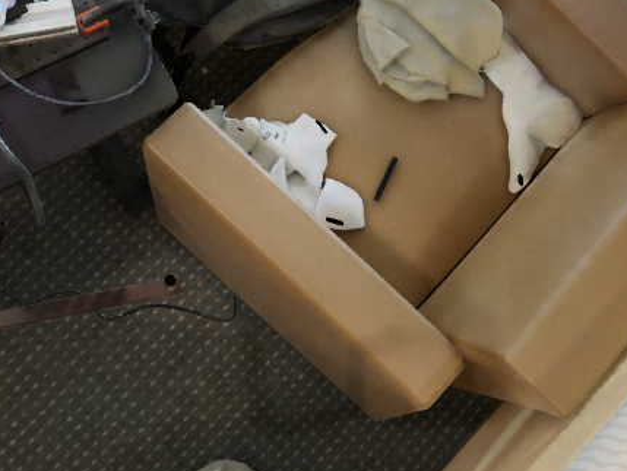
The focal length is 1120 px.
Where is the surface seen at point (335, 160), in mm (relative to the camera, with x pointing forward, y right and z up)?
(2041, 41, 138)

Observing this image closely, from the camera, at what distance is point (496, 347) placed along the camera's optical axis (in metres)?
1.640

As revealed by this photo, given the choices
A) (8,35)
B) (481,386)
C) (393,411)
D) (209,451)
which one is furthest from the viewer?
(209,451)

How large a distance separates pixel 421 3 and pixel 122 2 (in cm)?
56.8

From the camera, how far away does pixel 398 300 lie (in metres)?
1.770

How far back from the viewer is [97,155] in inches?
93.43

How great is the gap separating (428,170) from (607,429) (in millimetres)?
751

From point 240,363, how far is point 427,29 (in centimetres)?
80.7

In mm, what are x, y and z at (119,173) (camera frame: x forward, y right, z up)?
(2370, -397, 130)

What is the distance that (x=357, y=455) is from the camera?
2.346m

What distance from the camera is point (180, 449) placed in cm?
231.9

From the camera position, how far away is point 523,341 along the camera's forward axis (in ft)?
5.290

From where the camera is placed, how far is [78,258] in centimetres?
237.1

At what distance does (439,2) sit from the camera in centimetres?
201.1

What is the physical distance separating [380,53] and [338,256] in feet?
1.454

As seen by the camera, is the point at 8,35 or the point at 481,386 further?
the point at 481,386

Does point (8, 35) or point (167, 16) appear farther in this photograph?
point (167, 16)
